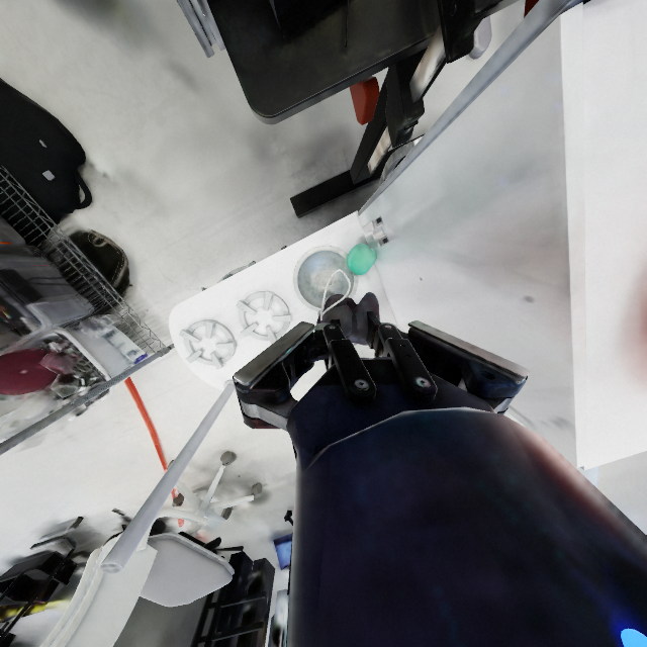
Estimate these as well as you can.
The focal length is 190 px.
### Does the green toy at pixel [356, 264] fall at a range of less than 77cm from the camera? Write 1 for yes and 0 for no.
1

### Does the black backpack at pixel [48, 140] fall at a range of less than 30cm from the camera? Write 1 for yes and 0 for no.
0

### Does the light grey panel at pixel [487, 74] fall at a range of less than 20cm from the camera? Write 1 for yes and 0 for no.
1

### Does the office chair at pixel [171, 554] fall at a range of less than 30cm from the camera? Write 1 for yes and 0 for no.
0

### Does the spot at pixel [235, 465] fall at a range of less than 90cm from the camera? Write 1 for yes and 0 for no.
0

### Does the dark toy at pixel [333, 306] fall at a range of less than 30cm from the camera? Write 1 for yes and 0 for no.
1

